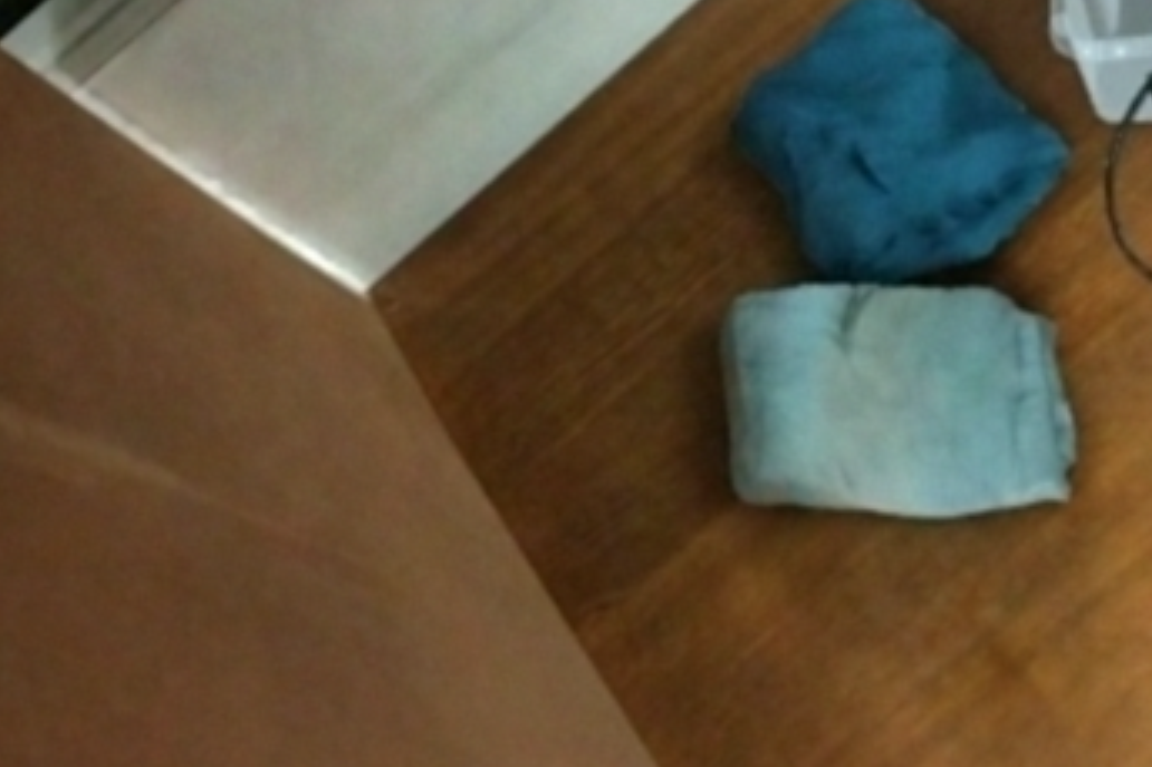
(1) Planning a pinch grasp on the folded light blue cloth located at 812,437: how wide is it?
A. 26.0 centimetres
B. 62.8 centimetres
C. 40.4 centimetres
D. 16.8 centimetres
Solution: D
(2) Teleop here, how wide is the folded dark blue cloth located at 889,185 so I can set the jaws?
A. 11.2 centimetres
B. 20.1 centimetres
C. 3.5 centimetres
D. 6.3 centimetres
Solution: B
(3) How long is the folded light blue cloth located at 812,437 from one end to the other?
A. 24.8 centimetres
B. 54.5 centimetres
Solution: A
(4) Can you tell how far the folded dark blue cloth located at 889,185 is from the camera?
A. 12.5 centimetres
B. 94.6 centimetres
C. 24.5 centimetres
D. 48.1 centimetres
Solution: B
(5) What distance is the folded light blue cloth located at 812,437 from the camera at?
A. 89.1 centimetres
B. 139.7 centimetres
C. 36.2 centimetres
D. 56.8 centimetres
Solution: A
